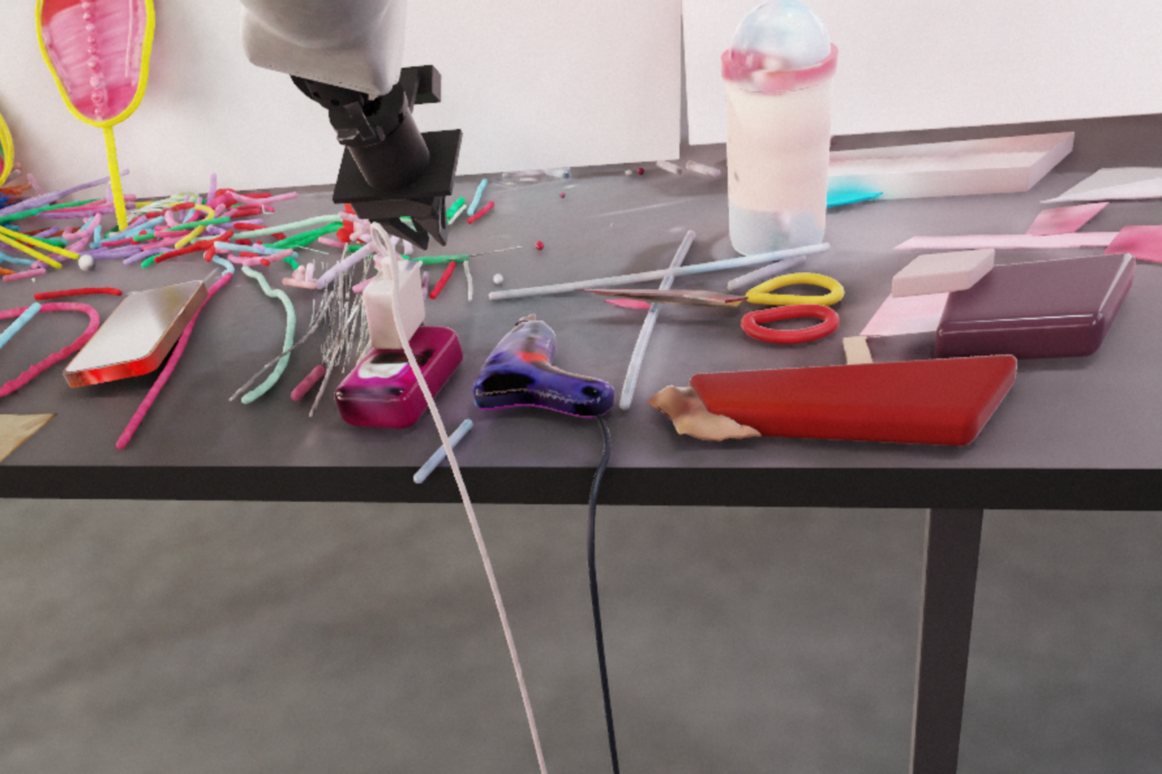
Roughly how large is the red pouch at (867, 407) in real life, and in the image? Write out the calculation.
Actual span ≈ 17.8 cm
Edges: (725, 416), (1002, 399)
Span in pixels = √((1002 - 725)² + (416 - 399)²) = 278 px
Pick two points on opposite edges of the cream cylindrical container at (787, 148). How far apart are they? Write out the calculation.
Actual span ≈ 8.4 cm
Edges: (726, 152), (829, 147)
Span in pixels = √((829 - 726)² + (152 - 147)²) = 103 px
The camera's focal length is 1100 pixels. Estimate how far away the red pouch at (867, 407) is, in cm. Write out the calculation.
Distance from the camera = focal length × actual span / span in pixels = 1100 × 17.8 / 278 = 70.4 cm
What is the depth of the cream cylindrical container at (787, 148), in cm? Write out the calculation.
Distance from the camera = focal length × actual span / span in pixels = 1100 × 8.4 / 103 = 89.7 cm
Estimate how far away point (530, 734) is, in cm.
151.6
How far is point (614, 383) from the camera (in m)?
0.825
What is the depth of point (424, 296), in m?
0.969
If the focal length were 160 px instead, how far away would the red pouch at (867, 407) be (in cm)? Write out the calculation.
Distance from the camera = focal length × actual span / span in pixels = 160 × 17.8 / 278 = 10.2 cm
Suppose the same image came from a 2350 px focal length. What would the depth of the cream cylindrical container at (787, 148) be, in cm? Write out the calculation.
Distance from the camera = focal length × actual span / span in pixels = 2350 × 8.4 / 103 = 191.7 cm
